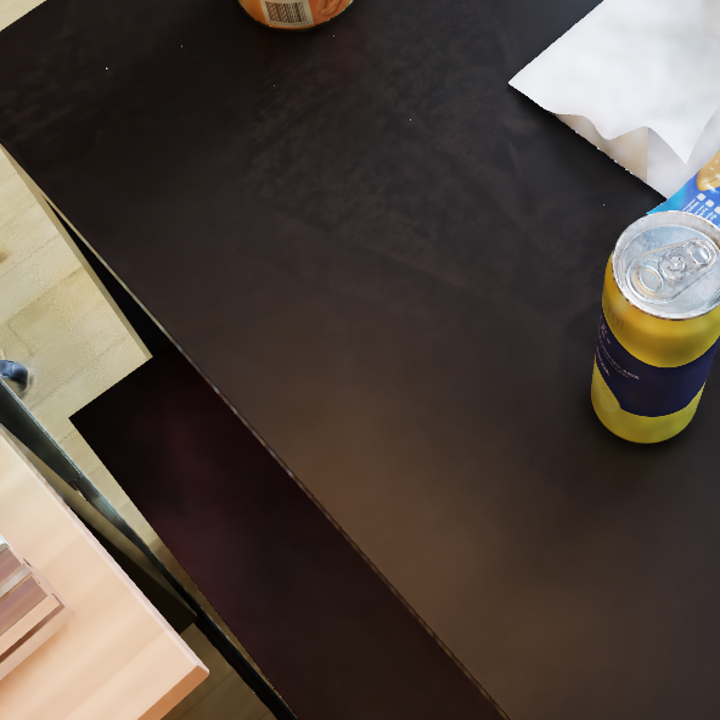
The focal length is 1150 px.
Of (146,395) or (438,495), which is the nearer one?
(438,495)

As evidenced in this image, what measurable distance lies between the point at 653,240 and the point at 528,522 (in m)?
0.175

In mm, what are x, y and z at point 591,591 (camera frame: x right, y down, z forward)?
(119, 119, 582)

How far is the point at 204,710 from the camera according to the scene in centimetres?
131.5

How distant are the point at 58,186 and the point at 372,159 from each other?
194 millimetres

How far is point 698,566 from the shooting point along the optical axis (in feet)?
1.903

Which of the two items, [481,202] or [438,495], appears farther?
[481,202]

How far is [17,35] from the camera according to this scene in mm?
794

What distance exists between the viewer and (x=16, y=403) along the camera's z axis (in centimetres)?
140.3

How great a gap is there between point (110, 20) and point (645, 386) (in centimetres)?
45.3

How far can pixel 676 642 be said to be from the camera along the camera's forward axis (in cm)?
56.5

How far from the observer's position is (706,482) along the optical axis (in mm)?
599

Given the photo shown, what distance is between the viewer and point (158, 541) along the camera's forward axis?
4.636 feet

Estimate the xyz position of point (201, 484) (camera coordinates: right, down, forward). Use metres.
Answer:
(-0.130, 0.103, 0.960)

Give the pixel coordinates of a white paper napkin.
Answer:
(623, 93)

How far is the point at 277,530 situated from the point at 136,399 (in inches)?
6.90

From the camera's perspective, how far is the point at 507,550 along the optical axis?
0.598m

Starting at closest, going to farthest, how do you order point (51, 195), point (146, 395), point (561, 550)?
1. point (561, 550)
2. point (51, 195)
3. point (146, 395)
